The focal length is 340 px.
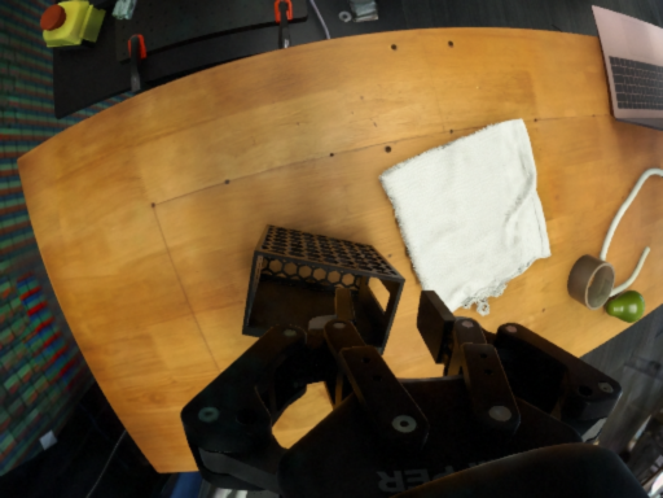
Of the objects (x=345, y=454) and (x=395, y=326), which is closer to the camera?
(x=345, y=454)

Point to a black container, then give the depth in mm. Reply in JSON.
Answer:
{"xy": [268, 309], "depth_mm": 332}

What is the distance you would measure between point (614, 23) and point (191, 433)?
782 mm

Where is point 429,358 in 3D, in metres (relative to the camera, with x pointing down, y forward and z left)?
(0.164, 0.472, -0.146)

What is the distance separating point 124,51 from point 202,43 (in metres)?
0.131

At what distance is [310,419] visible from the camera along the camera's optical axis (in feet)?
1.565

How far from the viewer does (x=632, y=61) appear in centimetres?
38.1

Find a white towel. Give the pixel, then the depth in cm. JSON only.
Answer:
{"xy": [449, 195], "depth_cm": 40.3}

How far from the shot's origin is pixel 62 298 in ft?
1.281

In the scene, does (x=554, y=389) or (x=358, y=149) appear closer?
(x=554, y=389)

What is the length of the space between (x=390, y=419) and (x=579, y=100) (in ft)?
1.895

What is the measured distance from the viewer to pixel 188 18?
1.308 ft

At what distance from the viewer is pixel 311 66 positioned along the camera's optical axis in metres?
0.360

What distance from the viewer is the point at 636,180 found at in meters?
0.448

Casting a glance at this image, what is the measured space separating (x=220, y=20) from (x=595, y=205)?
0.671 m

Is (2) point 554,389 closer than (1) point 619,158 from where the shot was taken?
Yes

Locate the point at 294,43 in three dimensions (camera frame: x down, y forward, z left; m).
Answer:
(-0.308, 0.440, 0.055)

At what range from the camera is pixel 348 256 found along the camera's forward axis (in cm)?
33.1

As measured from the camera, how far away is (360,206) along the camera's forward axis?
407mm

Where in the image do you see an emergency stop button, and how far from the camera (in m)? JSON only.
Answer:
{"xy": [62, 27], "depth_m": 0.320}

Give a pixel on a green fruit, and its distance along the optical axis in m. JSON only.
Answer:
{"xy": [628, 313], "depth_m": 0.453}
